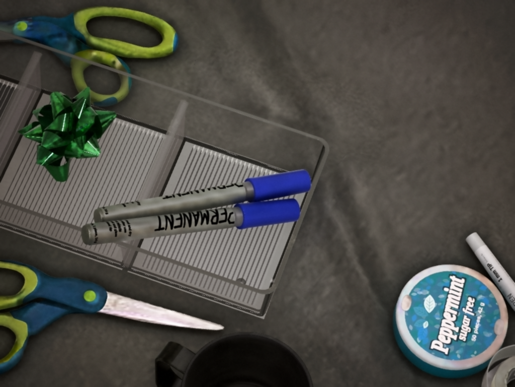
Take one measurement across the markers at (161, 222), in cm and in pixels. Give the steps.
Physical span: about 1.4 cm
Endpoints: (160, 215), (163, 236)
Span in pixels = sqrt((163 - 160)^2 + (236 - 215)^2) = 21 px
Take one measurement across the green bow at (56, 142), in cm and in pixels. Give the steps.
Physical span: about 5.6 cm
Endpoints: (36, 164), (90, 107)
Span in pixels = sqrt((90 - 36)^2 + (164 - 107)^2) = 79 px
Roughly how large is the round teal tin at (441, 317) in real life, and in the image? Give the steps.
Physical span: about 7.8 cm
Endpoints: (397, 301), (503, 340)
Span in pixels = sqrt((503 - 397)^2 + (340 - 301)^2) = 113 px
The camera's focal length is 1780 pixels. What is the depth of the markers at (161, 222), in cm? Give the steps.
Distance from the camera = focal length * physical span / span in pixels = 1780 * 1.4 / 21 = 118.7 cm
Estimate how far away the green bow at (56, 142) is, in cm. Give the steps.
Distance from the camera = focal length * physical span / span in pixels = 1780 * 5.6 / 79 = 126.2 cm
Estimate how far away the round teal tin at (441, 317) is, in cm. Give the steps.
Distance from the camera = focal length * physical span / span in pixels = 1780 * 7.8 / 113 = 122.9 cm
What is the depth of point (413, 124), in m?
1.32
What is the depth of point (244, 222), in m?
1.24
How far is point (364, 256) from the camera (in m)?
1.27
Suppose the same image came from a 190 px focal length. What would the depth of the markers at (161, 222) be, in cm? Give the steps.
Distance from the camera = focal length * physical span / span in pixels = 190 * 1.4 / 21 = 12.7 cm
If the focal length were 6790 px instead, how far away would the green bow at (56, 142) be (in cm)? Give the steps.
Distance from the camera = focal length * physical span / span in pixels = 6790 * 5.6 / 79 = 481.3 cm
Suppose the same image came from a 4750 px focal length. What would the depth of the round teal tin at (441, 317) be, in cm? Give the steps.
Distance from the camera = focal length * physical span / span in pixels = 4750 * 7.8 / 113 = 327.9 cm
